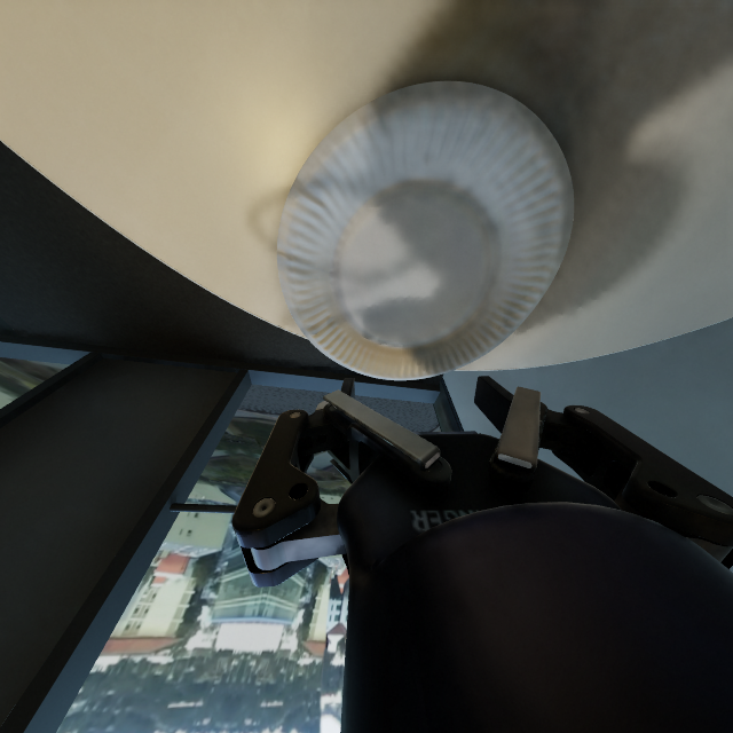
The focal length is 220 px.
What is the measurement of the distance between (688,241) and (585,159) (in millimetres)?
130

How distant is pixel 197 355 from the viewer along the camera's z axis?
1638 millimetres

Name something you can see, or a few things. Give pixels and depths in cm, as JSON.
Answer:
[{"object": "white paper plate", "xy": [428, 210], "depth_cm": 17.2}]

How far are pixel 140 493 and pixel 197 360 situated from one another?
2.926 ft

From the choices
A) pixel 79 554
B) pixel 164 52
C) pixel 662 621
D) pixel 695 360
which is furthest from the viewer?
pixel 79 554

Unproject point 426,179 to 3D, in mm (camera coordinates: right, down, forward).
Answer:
(43, -135, 161)

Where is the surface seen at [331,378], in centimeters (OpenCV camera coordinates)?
(-26.4, 9.1, 168.8)

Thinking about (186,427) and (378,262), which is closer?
(378,262)

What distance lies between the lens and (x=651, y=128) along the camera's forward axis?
5.76 inches

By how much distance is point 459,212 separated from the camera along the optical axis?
0.173 metres

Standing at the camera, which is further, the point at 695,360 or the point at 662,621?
the point at 695,360

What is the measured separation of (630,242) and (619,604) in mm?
287

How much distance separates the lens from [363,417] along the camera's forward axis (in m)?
0.091

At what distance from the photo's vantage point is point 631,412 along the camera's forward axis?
1.962 feet

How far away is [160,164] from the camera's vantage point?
15.6 cm

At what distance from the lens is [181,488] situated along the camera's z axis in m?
1.051

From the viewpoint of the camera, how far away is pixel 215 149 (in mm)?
152

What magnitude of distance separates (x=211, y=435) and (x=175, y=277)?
922 millimetres
